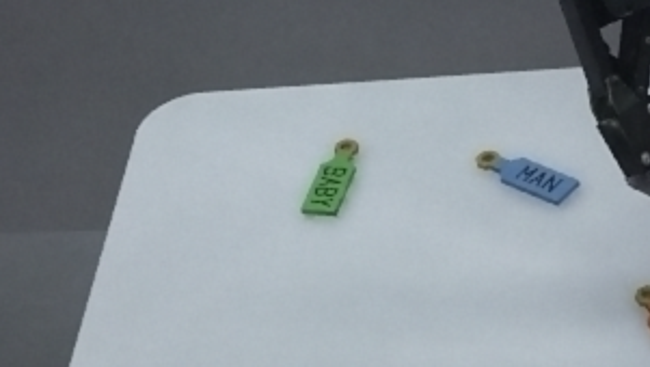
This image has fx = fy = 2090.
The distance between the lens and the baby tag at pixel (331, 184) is 1.25m.
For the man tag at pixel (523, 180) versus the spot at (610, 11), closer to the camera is the spot at (610, 11).
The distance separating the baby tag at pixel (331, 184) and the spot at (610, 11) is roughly 0.27m.
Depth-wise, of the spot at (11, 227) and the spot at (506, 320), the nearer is the spot at (506, 320).
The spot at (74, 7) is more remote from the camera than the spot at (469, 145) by 1.61m.
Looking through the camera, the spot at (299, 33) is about 2.74m away.
